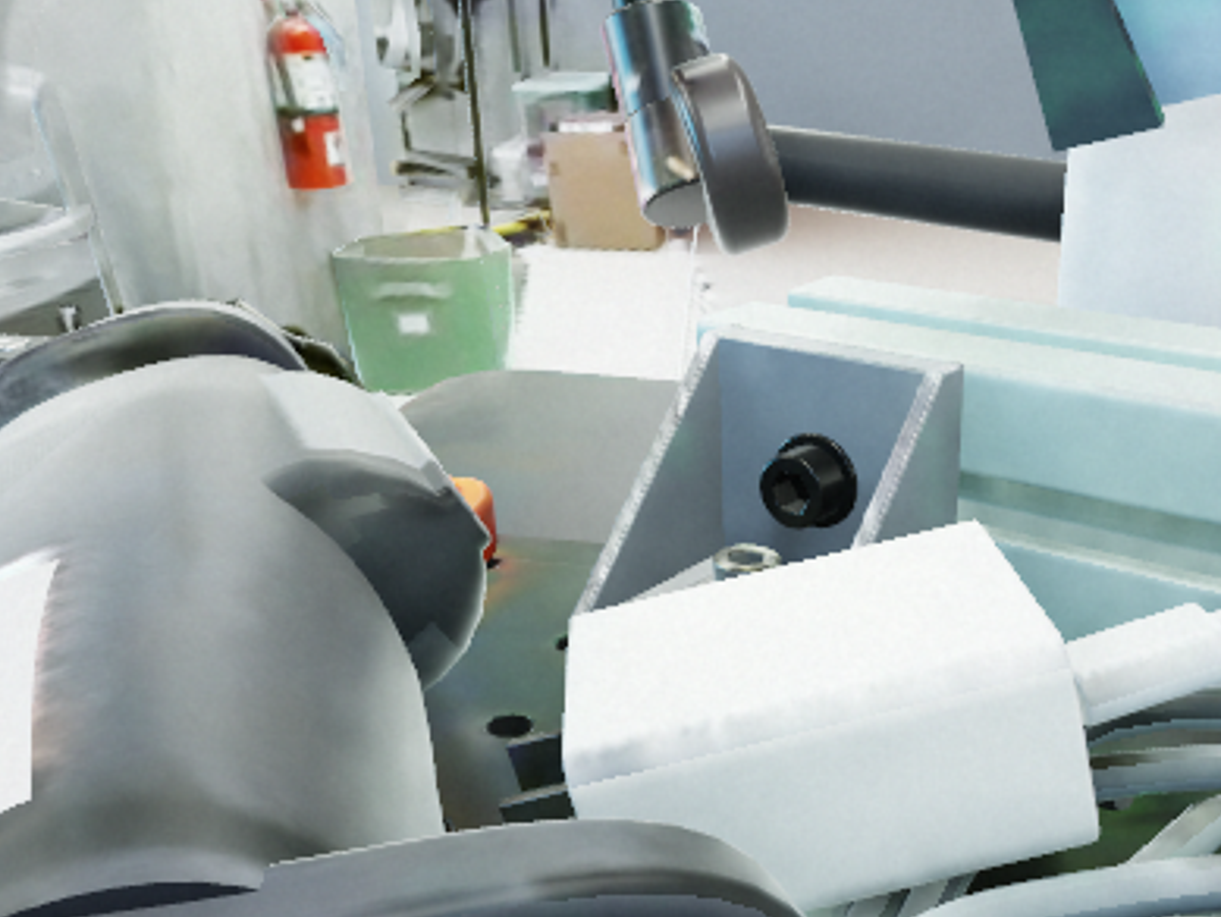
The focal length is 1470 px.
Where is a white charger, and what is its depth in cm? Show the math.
Location: (858, 777)
Opposite edges: (500, 810), (1073, 672)
Size in the image = √((1073 − 500)² + (810 − 672)²) = 589 px
Actual size ≈ 5.8 cm
Distance = focal length × actual size / size in the image = 1470 × 5.8 / 589 = 14.5 cm
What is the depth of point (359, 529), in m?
0.116
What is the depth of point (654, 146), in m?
0.411
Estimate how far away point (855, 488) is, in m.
0.208
